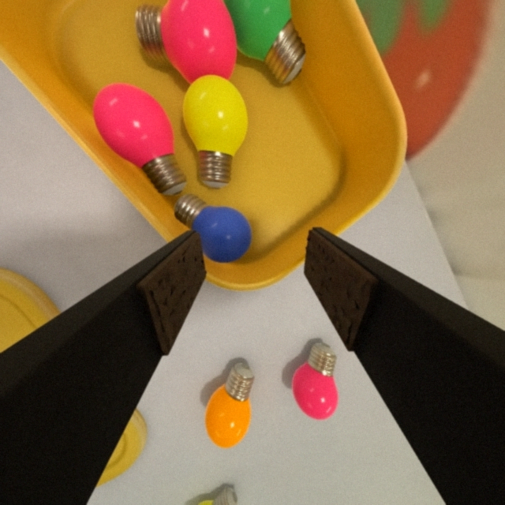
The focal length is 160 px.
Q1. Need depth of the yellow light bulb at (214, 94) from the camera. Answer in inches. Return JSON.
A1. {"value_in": 3.7}

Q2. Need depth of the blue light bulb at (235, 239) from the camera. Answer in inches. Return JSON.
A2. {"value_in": 4.3}

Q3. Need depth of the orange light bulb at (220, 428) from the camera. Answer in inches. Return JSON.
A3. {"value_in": 5.4}

